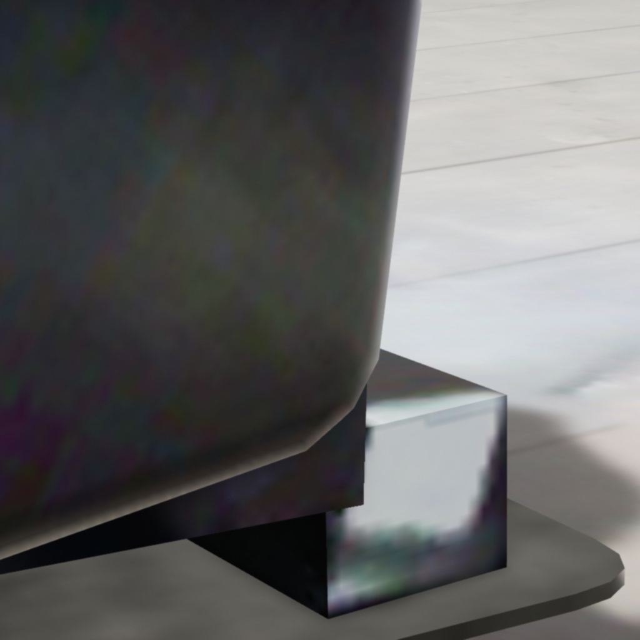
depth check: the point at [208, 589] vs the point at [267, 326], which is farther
the point at [208, 589]

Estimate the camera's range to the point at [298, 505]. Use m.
0.428 m

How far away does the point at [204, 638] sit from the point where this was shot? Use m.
0.438 m

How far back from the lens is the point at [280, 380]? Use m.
0.382 m

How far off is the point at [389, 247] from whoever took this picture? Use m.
0.402 m

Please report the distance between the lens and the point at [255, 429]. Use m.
0.381 m

